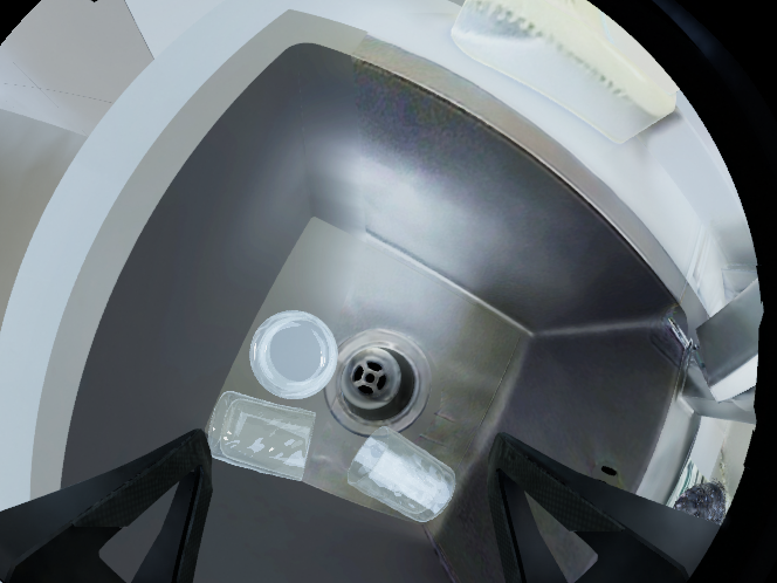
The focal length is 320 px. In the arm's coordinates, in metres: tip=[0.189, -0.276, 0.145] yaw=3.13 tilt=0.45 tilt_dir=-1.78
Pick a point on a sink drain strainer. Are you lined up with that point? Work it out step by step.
Sink drain strainer: at (369, 388)
Where the gripper would land: (328, 374)
Error right in the image ~ 0.053 m
Error up in the image ~ -0.025 m
Image right, in the arm's axes = (cos(yaw), sin(yaw)) = (cos(3.13), sin(3.13)) = (-1.000, 0.012)
Image up, in the arm's axes = (-sin(yaw), cos(yaw)) = (-0.012, -1.000)
Move = error right * image right + error up * image up = 0.053 * (-1.000, 0.012) + (-0.025) * (-0.012, -1.000) = (-0.053, 0.026) m
Goal = tip + move = (0.189, -0.276) + (-0.053, 0.026) = (0.136, -0.250) m
Distance to move = sqrt((-0.053)**2 + 0.026**2) = 0.059 m
Lined up (within 0.02 m)? 0.059 >= 0.02, so no
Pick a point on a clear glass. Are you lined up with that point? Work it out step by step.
Clear glass: at (420, 482)
Where the gripper would land: (328, 374)
Error right in the image ~ 0.081 m
Error up in the image ~ -0.094 m
Image right, in the arm's axes = (cos(yaw), sin(yaw)) = (cos(3.13), sin(3.13)) = (-1.000, 0.012)
Image up, in the arm's axes = (-sin(yaw), cos(yaw)) = (-0.012, -1.000)
Move = error right * image right + error up * image up = 0.081 * (-1.000, 0.012) + (-0.094) * (-0.012, -1.000) = (-0.080, 0.095) m
Goal = tip + move = (0.189, -0.276) + (-0.080, 0.095) = (0.109, -0.181) m
Distance to move = sqrt((-0.080)**2 + 0.095**2) = 0.124 m
Lined up (within 0.02 m)? 0.124 >= 0.02, so no
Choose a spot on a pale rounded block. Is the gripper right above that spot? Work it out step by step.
Pale rounded block: at (510, 42)
Where the gripper would land: (328, 374)
Error right in the image ~ 0.081 m
Error up in the image ~ 0.194 m
Image right, in the arm's axes = (cos(yaw), sin(yaw)) = (cos(3.13), sin(3.13)) = (-1.000, 0.012)
Image up, in the arm's axes = (-sin(yaw), cos(yaw)) = (-0.012, -1.000)
Move = error right * image right + error up * image up = 0.081 * (-1.000, 0.012) + 0.194 * (-0.012, -1.000) = (-0.083, -0.193) m
Goal = tip + move = (0.189, -0.276) + (-0.083, -0.193) = (0.106, -0.469) m
Distance to move = sqrt((-0.083)**2 + (-0.193)**2) = 0.210 m
Lined up (within 0.02 m)? 0.210 >= 0.02, so no
